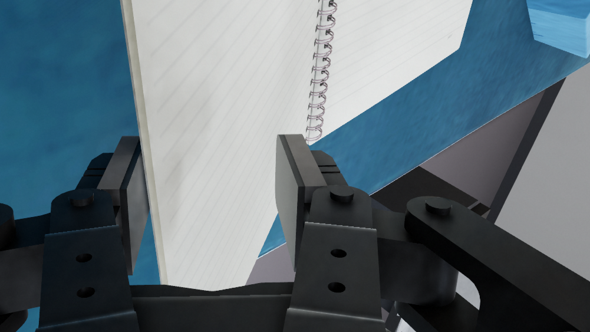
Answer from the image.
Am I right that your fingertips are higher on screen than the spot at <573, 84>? No.
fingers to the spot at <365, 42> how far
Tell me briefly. Looks like 224 millimetres.
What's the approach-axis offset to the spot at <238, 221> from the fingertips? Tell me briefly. Approx. 69 millimetres.
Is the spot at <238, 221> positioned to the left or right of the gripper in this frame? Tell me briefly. Right, no doubt.
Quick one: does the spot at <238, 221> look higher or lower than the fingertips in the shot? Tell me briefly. The spot at <238, 221> is lower in the shot.
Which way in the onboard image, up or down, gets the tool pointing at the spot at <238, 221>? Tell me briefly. Shift down, then it points at the spot at <238, 221>.
